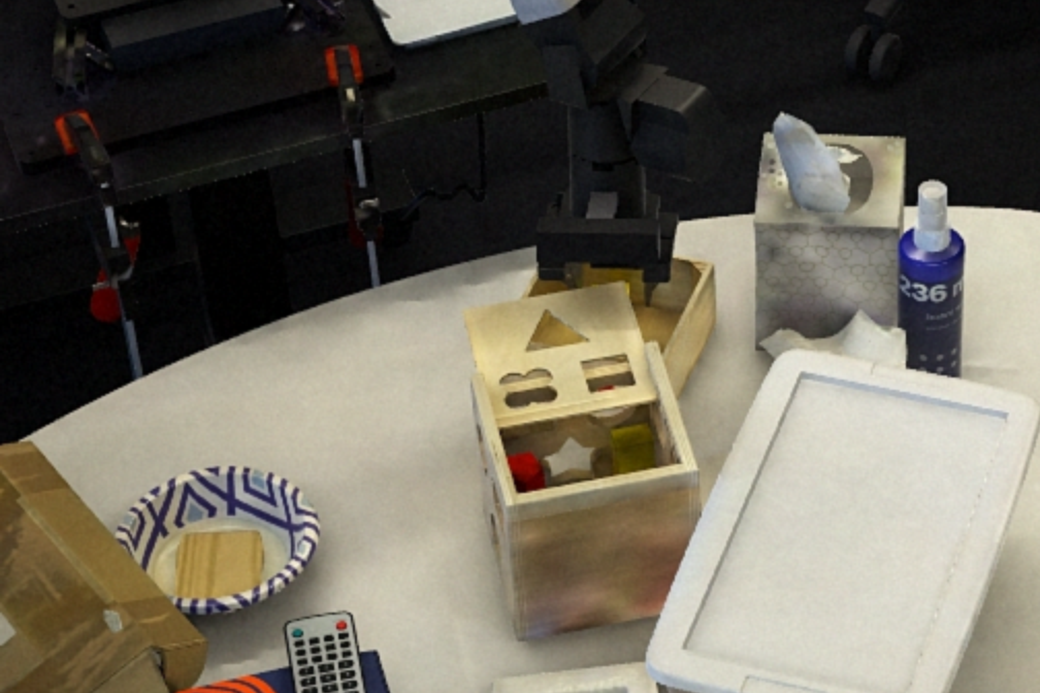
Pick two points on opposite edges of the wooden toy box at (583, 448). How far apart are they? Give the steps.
Real size ≈ 25.6 cm
Edges: (555, 292), (614, 622)
Size in the image = √((614 - 555)² + (622 - 292)²) = 335 px
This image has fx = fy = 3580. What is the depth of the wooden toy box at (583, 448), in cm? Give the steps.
Distance = focal length × real size / size in the image = 3580 × 25.6 / 335 = 273.6 cm
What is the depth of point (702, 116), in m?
2.639
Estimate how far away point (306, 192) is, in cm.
402.0
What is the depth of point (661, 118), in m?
2.638
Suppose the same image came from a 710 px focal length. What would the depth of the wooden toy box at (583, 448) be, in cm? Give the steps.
Distance = focal length × real size / size in the image = 710 × 25.6 / 335 = 54.3 cm
